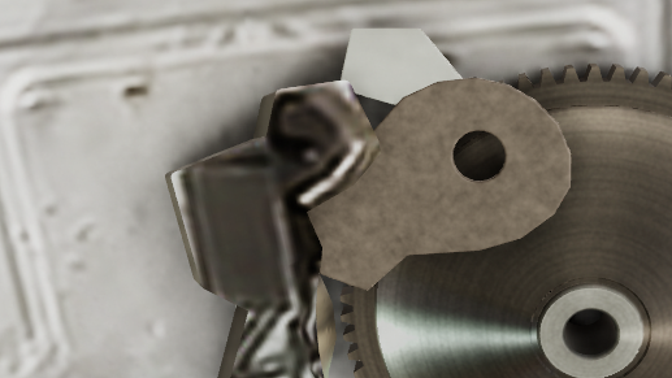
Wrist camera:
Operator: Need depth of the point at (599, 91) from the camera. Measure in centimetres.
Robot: 20.7
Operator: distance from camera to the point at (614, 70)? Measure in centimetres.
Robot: 20.6
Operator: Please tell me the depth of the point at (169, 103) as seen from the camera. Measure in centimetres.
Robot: 23.1
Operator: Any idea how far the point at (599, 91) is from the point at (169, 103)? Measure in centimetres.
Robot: 10.8
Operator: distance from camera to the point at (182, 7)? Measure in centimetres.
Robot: 22.3
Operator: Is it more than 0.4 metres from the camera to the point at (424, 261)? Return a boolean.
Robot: False
